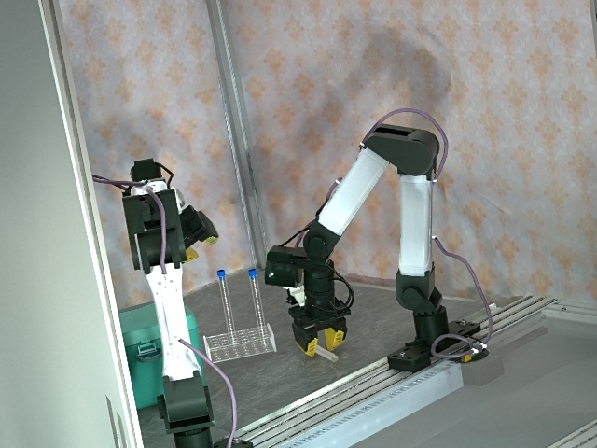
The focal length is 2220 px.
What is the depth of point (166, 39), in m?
4.653
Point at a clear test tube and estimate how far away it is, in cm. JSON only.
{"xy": [223, 291], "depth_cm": 429.6}
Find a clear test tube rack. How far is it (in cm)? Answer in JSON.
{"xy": [270, 345], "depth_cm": 430.8}
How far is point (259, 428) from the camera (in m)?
3.930
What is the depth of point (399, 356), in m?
4.077
